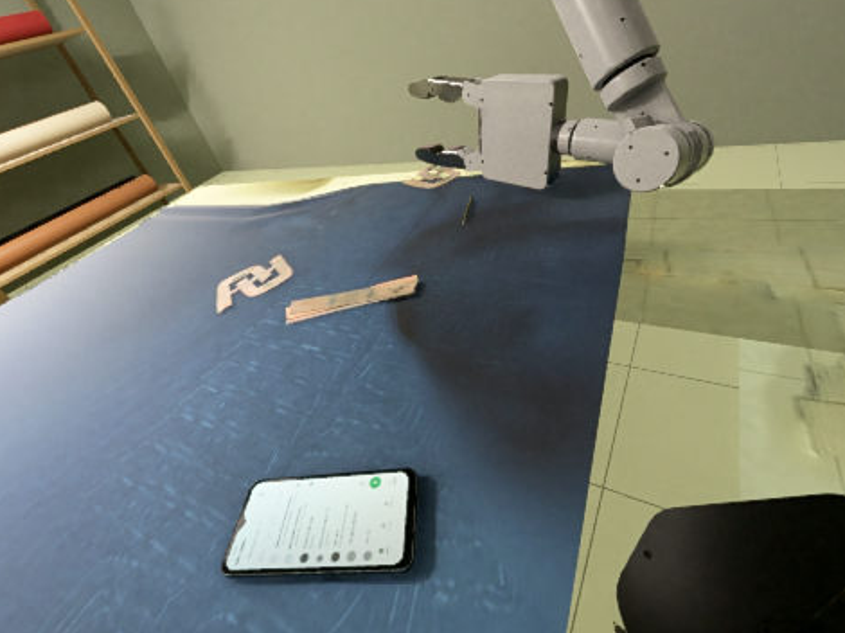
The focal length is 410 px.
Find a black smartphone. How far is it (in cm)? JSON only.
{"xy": [383, 518], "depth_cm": 31.8}
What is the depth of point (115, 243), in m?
1.056
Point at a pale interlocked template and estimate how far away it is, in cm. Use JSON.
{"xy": [263, 276], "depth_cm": 70.3}
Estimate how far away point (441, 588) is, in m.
0.281
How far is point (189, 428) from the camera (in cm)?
46.3
